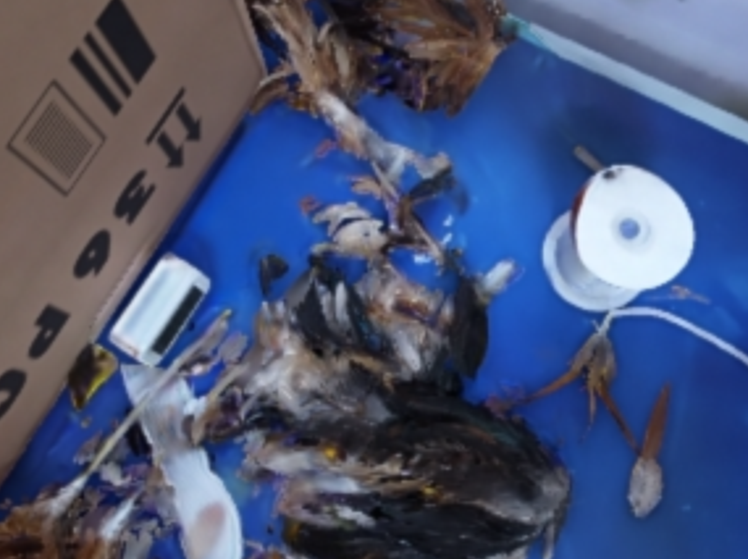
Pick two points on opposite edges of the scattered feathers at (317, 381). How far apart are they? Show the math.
Physical size: about 12.4 cm
Edges: (261, 310), (351, 424)
Size in the image = sqrt((351 - 261)^2 + (424 - 310)^2) = 145 px
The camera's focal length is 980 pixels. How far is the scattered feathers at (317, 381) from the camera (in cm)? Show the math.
Distance = focal length * physical size / size in the image = 980 * 12.4 / 145 = 83.8 cm
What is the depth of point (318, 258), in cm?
87.2
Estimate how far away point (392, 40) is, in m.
0.895
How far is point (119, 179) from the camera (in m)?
0.733
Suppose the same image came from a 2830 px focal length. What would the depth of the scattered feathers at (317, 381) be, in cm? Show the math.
Distance = focal length * physical size / size in the image = 2830 * 12.4 / 145 = 242.0 cm
